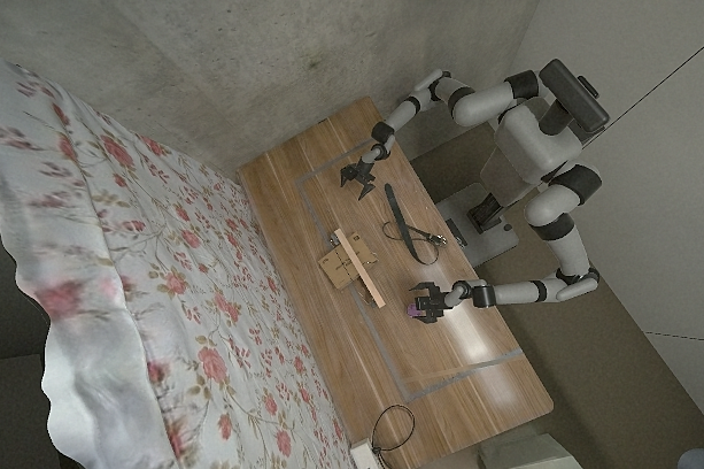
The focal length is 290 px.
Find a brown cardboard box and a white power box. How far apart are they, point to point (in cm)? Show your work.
Brown cardboard box: at (335, 270), depth ≈ 118.5 cm
White power box: at (371, 463), depth ≈ 105.6 cm
Gap across the image ≈ 70.4 cm
Depth gap = 118.5 − 105.6 = 12.9 cm
Total distance = √(gap across the image² + depth gap²) = √(70.4² + 12.9²) = 71.6 cm
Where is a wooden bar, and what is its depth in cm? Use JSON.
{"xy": [342, 239], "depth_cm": 118.6}
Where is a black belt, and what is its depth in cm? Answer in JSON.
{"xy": [412, 250], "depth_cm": 118.3}
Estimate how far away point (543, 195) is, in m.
0.746
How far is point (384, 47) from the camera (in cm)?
116.8
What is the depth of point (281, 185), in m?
1.376
